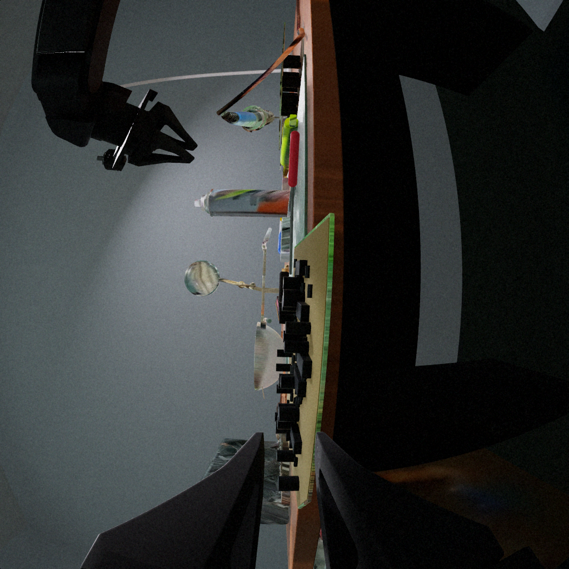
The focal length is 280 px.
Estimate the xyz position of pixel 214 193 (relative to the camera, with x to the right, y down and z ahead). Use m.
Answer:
(-0.113, -0.146, 0.419)

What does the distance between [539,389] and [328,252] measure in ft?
2.386

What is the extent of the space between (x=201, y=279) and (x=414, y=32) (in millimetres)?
982

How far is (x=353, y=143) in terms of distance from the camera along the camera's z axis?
75.2 cm

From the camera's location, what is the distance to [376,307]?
0.741m

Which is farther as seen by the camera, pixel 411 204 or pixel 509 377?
pixel 411 204

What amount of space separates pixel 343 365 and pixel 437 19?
111.2cm

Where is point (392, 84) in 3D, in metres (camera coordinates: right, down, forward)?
(0.390, -0.722, 0.763)

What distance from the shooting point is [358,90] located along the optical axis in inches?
29.85

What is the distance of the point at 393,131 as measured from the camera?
29.81 inches

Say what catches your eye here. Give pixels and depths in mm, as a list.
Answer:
- spray can (259, 202): 420 mm
- circuit board (303, 325): 121 mm
- blue soldering iron (253, 116): 334 mm

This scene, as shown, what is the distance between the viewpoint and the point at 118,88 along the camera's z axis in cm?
23.7

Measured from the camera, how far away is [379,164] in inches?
29.62

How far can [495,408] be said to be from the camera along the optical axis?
1.288 feet

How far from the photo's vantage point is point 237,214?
433 mm

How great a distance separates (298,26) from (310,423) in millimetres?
481

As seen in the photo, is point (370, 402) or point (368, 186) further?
point (368, 186)
